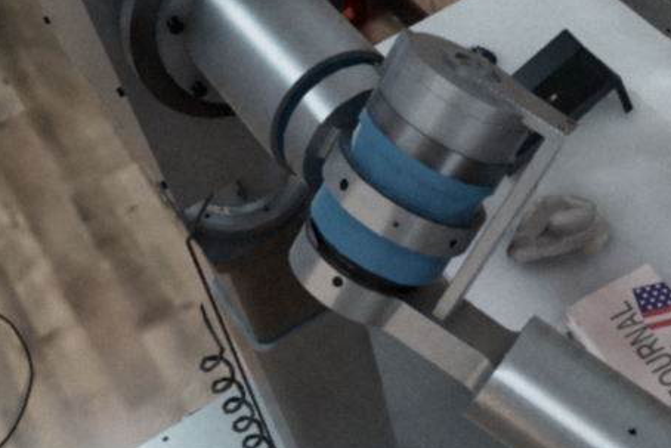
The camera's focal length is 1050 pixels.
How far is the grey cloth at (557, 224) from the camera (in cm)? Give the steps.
True size ≈ 11.9 cm
Endpoints: (516, 229), (605, 220)
Size in pixels = √((605 - 516)² + (229 - 220)²) = 89 px
Distance from the camera = focal length · true size / size in pixels = 1050 · 11.9 / 89 = 140.4 cm
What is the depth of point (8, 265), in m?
2.522
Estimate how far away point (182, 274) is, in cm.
242.1
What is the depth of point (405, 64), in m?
0.554
